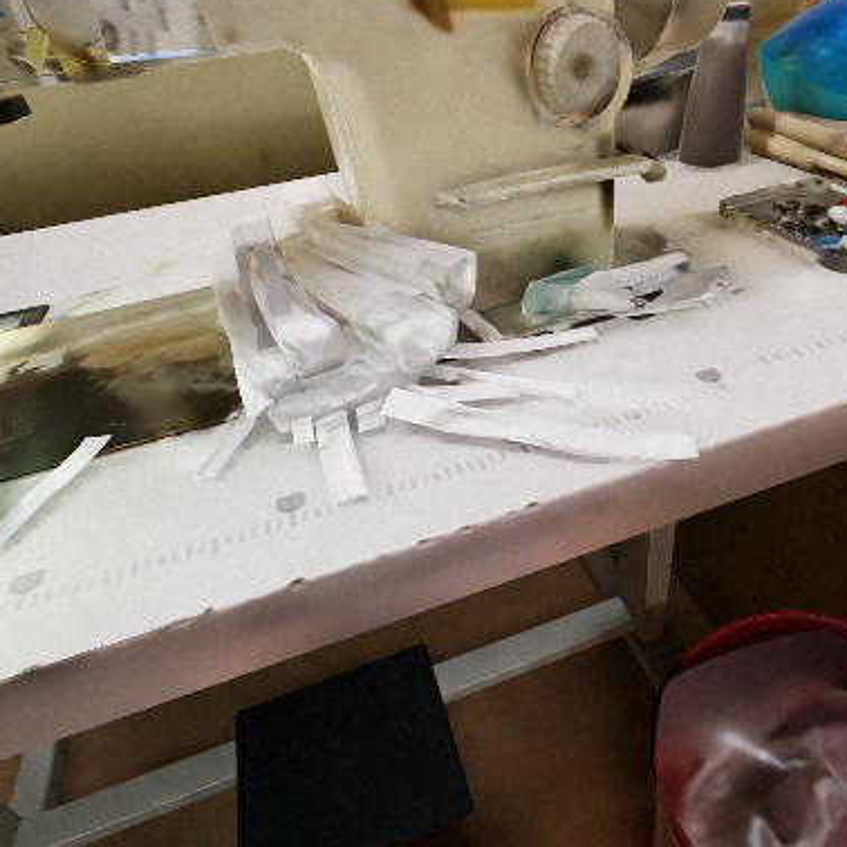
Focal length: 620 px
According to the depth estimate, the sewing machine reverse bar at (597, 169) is 12.7 inches from the camera.
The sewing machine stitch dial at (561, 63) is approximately 1.7 inches in width.
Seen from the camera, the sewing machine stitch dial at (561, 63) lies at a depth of 11.3 inches.
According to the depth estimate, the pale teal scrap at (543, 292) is 13.7 inches from the camera.
